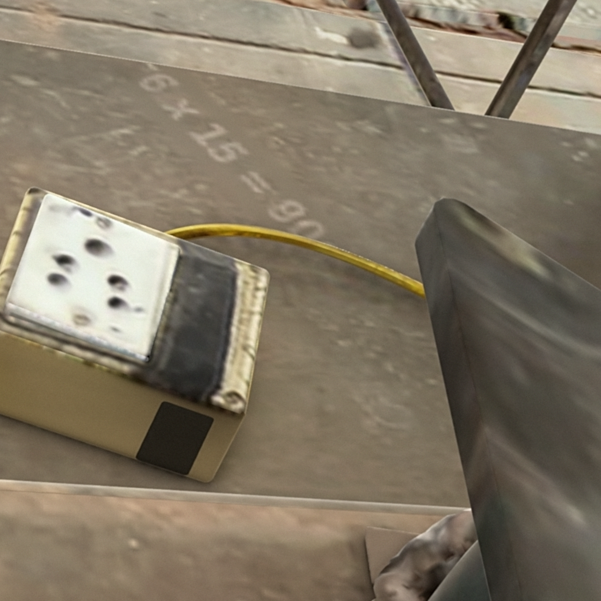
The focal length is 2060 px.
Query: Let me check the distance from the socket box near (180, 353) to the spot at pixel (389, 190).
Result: 186 mm
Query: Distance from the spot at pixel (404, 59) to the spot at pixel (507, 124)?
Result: 259 mm
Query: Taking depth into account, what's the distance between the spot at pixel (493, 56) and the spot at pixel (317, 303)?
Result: 441 mm
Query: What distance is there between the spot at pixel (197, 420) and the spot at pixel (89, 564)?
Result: 87 mm
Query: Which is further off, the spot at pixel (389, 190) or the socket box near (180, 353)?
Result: the spot at pixel (389, 190)
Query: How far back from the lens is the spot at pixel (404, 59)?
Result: 1135 mm
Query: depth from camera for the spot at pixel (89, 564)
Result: 585 mm
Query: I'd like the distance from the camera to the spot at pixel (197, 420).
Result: 660 mm
